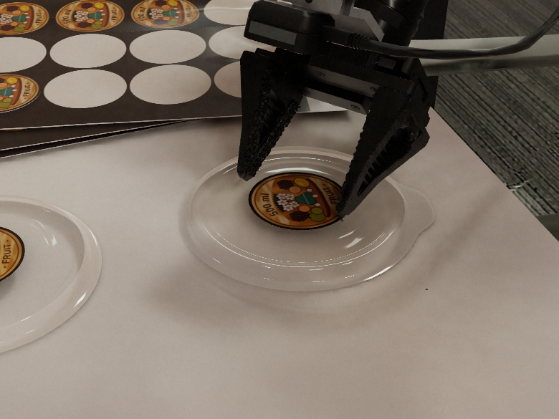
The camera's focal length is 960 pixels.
Operator: In this picture, how far from the camera is pixel column 305, row 184 (millimetres)? Tell me briefly.
Robot: Roughly 632 mm from the viewpoint.
Operator: Could you estimate how much farther pixel column 21, row 60 is from the camera than the clear plastic container lid at column 307, row 262 (millimetres)? Tell me briefly.
Robot: by 208 mm
Operator: I'd like the distance from the camera to pixel column 160, row 41. (in millimetres) Tell me briefly.
Robot: 810 mm or so.
Operator: How far apart, point to point, are the clear plastic container lid at column 307, row 262 and pixel column 160, row 41 (millimetres)? Tell me briefly.
Robot: It comes to 316 mm.
Operator: Is it pixel column 139, row 85 or pixel column 363, row 181 that's closer to the camera? Tell me briefly.
Robot: I'd say pixel column 363, row 181.
Operator: From the camera, how far is pixel column 425, row 38 (millimetres)? Tell me briefly.
Robot: Around 1115 mm.
Operator: How far does the camera sit from pixel column 427, row 16 (millimetres)? Tell me briefly.
Robot: 1099 mm from the camera.
